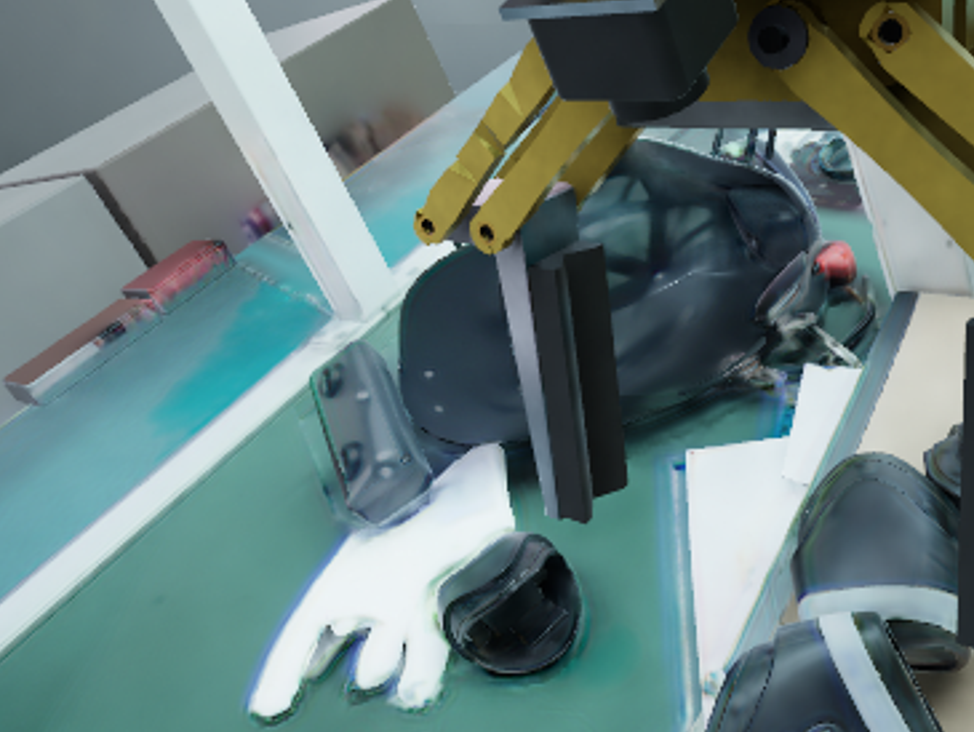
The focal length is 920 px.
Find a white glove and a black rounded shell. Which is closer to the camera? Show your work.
White glove: pixel (425, 538), depth ≈ 43.6 cm
Black rounded shell: pixel (481, 602), depth ≈ 35.0 cm
Depths: 35.0 < 43.6
Closer: black rounded shell
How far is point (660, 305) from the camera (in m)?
0.522
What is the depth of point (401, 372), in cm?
50.9
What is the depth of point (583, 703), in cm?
33.9
